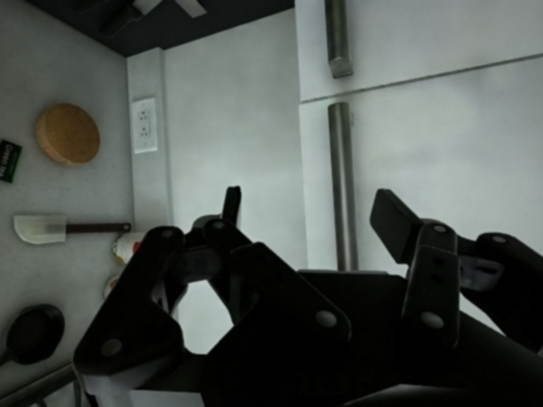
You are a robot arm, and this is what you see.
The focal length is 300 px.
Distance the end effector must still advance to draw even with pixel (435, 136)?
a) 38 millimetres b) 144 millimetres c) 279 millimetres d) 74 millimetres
d

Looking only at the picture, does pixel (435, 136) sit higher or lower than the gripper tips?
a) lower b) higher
b

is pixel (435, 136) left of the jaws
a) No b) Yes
a

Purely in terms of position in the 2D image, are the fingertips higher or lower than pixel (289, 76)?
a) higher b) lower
b

